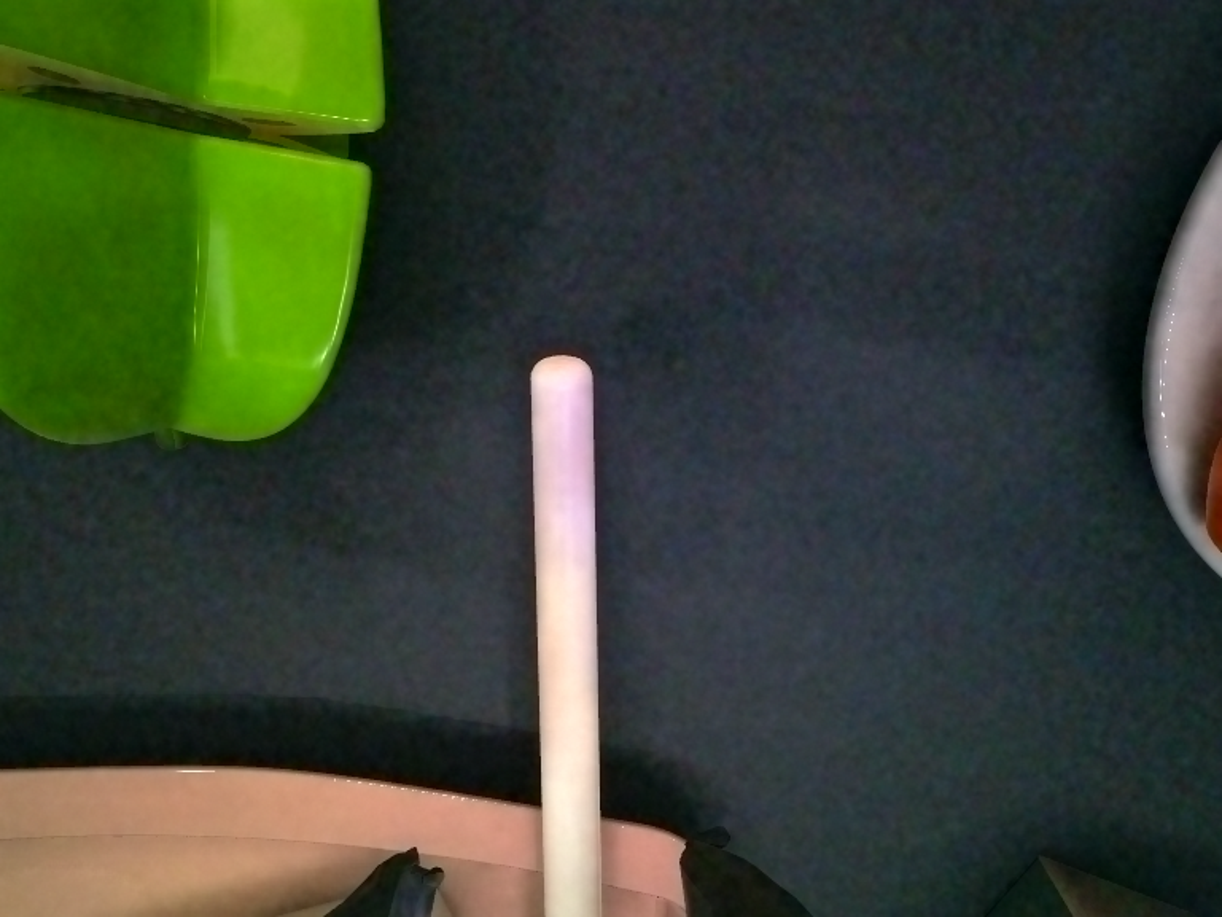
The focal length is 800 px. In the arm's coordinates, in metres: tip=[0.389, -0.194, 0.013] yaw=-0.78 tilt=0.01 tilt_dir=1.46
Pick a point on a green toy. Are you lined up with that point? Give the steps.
Green toy: at (247, 258)
Going straight down, the gripper lands at: (570, 743)
Gap right in the image ≈ -0.028 m
Gap up in the image ≈ 0.065 m
Image right, in the arm's axes = (cos(yaw), sin(yaw)) = (cos(-0.78), sin(-0.78)) = (0.711, -0.703)
Image up, in the arm's axes = (-sin(yaw), cos(yaw)) = (0.703, 0.711)
Move = gap right * image right + gap up * image up = -0.028 * (0.711, -0.703) + 0.065 * (0.703, 0.711) = (0.026, 0.066) m
Goal = tip + move = (0.389, -0.194) + (0.026, 0.066) = (0.415, -0.128) m
Distance to move = sqrt(0.026^2 + 0.066^2) = 0.071 m
Lined up (within 0.02 m)? 0.071 >= 0.02, so no
